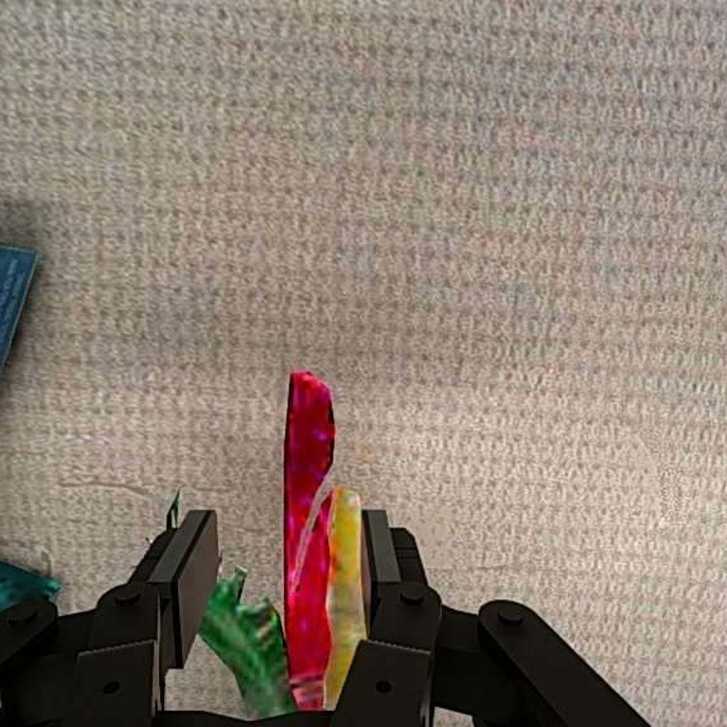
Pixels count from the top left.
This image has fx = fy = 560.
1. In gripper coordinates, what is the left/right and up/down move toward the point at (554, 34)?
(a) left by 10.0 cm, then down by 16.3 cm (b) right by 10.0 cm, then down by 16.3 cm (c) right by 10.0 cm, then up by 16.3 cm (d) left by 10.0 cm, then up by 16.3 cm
c
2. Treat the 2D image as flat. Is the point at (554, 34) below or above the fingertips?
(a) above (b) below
a
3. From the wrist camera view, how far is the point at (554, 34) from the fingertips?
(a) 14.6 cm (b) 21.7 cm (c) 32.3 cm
b
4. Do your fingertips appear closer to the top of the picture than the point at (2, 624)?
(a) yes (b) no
a
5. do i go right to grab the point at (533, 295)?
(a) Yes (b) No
a
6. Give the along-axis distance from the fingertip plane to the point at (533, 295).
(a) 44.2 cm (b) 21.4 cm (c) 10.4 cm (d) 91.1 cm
c
